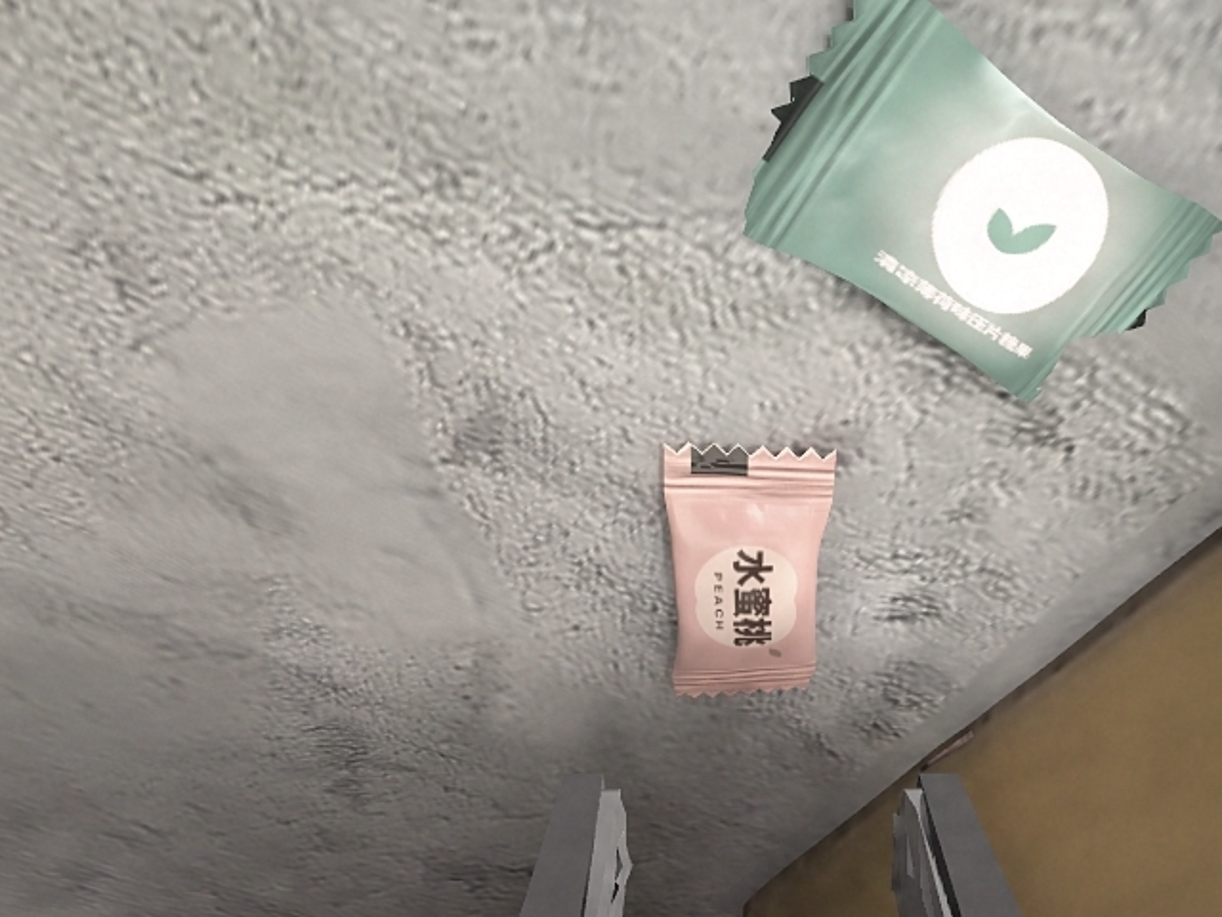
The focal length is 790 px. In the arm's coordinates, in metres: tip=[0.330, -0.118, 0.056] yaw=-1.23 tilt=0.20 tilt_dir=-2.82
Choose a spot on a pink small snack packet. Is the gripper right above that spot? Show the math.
Pink small snack packet: pixel (749, 598)
Where the gripper would land: (750, 623)
Error right in the image ≈ 0.000 m
Error up in the image ≈ 0.005 m
Image right, in the arm's axes = (cos(yaw), sin(yaw)) = (cos(-1.23), sin(-1.23)) = (0.334, -0.942)
Image up, in the arm's axes = (-sin(yaw), cos(yaw)) = (0.942, 0.334)
Move = error right * image right + error up * image up = 0.000 * (0.334, -0.942) + 0.005 * (0.942, 0.334) = (0.005, 0.002) m
Goal = tip + move = (0.330, -0.118) + (0.005, 0.002) = (0.335, -0.116) m
Length of the move = sqrt(0.005^2 + 0.002^2) = 0.005 m
Lined up (within 0.02 m)? 0.005 < 0.02, so yes
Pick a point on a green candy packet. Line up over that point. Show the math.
Green candy packet: pixel (949, 226)
Where the gripper would land: (750, 623)
Error right in the image ≈ 0.019 m
Error up in the image ≈ 0.059 m
Image right, in the arm's axes = (cos(yaw), sin(yaw)) = (cos(-1.23), sin(-1.23)) = (0.334, -0.942)
Image up, in the arm's axes = (-sin(yaw), cos(yaw)) = (0.942, 0.334)
Move = error right * image right + error up * image up = 0.019 * (0.334, -0.942) + 0.059 * (0.942, 0.334) = (0.062, 0.002) m
Goal = tip + move = (0.330, -0.118) + (0.062, 0.002) = (0.392, -0.116) m
Length of the move = sqrt(0.062^2 + 0.002^2) = 0.062 m
Lined up before moving (within 0.02 m)? 0.062 >= 0.02, so no
